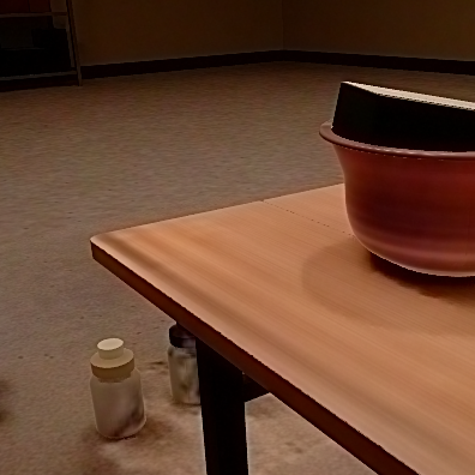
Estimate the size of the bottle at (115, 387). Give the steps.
Real size ≈ 14.9 cm
Edges: (109, 338), (123, 437)
Apparent size = √((123 - 109)² + (437 - 338)²) = 100 px
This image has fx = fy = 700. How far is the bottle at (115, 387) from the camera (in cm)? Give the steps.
Depth = focal length × real size / apparent size = 700 × 14.9 / 100 = 104.3 cm
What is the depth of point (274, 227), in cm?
49.8
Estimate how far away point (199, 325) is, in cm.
36.1
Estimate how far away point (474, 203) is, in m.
0.36
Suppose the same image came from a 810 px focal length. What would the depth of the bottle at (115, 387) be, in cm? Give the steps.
Depth = focal length × real size / apparent size = 810 × 14.9 / 100 = 120.7 cm
